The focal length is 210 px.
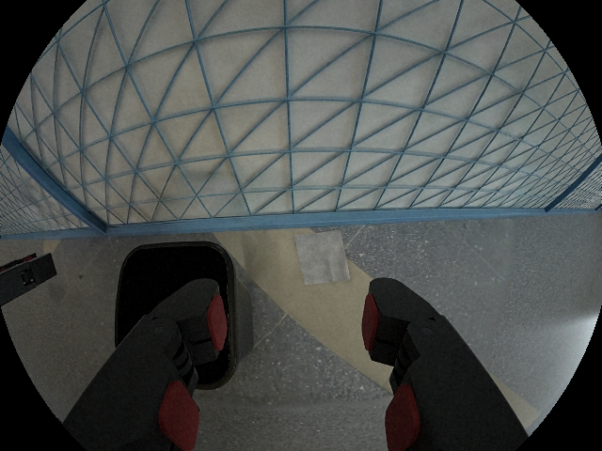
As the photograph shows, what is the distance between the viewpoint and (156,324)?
0.086m

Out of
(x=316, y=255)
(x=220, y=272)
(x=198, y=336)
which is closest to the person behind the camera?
(x=198, y=336)

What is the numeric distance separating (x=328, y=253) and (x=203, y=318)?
45.4 cm

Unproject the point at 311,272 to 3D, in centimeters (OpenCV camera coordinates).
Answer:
(2.6, 11.4, 51.7)

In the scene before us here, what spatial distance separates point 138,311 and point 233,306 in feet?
0.703

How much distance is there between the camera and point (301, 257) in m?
0.532

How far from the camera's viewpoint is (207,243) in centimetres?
29.8

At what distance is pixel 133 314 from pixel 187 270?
14.4 cm

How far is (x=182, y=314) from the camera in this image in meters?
0.101

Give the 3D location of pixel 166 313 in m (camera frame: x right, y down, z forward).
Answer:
(-0.078, 0.051, 0.099)

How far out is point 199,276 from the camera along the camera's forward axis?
1.362 feet

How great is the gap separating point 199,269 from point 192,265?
0.069ft

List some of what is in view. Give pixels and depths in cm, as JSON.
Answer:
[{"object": "grey cloth", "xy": [317, 268], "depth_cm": 52.1}]

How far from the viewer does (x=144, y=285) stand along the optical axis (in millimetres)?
322

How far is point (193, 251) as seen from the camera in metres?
0.310

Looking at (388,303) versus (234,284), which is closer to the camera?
(388,303)

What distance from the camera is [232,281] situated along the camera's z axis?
27.4 centimetres
